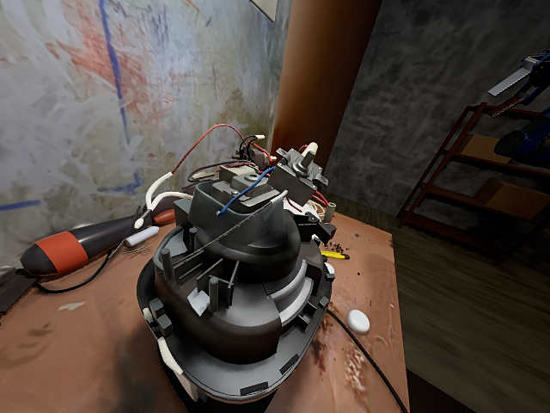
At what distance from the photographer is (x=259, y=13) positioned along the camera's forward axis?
54.5cm

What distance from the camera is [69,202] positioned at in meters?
0.335

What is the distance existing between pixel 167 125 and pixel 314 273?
19.12 inches

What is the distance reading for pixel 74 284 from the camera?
0.975 feet

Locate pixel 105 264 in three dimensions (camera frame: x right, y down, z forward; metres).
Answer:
(-0.327, 0.112, 0.333)

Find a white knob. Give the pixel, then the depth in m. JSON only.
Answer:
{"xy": [363, 326], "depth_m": 0.308}

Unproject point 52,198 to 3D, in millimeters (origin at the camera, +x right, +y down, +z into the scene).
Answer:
(-403, -15, 314)

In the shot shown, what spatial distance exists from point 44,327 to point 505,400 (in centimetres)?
172.1

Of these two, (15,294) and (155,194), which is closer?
(15,294)

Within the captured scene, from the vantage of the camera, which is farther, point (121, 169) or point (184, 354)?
point (121, 169)

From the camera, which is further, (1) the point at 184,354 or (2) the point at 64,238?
(2) the point at 64,238

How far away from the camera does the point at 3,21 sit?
0.722ft

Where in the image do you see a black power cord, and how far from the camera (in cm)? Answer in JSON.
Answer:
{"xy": [341, 323], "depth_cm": 31.7}

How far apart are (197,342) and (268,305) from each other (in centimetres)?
6.6

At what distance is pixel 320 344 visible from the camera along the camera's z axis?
287 millimetres

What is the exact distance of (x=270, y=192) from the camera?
6.80 inches

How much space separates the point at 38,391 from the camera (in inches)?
7.70

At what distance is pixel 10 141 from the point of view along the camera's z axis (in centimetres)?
25.6

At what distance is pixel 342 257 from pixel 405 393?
25.2 centimetres
